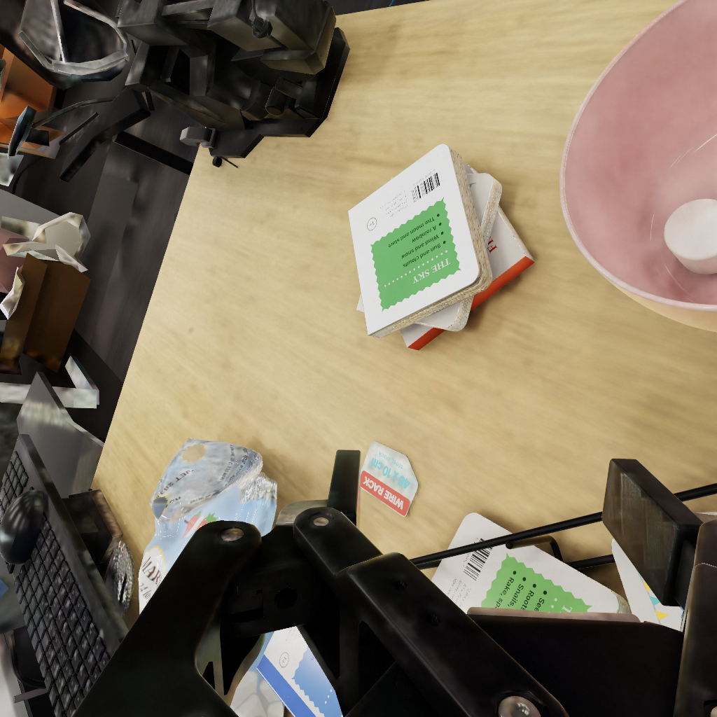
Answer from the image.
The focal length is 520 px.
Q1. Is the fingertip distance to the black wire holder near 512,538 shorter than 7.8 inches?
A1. Yes.

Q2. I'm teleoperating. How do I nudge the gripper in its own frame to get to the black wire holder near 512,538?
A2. 1.3 inches right; 2.7 inches down; 2.7 inches forward.

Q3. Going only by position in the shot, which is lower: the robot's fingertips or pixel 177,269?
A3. The robot's fingertips.

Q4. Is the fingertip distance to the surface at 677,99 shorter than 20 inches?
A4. Yes.

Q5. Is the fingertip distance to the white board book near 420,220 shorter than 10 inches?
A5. Yes.

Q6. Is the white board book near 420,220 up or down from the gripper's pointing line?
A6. Up.

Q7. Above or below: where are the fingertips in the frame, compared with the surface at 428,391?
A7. Below.

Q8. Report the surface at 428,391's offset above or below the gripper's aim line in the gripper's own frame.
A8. 1.4 inches down.

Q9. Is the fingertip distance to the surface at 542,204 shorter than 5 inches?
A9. No.

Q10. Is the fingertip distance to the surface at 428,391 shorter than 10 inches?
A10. Yes.

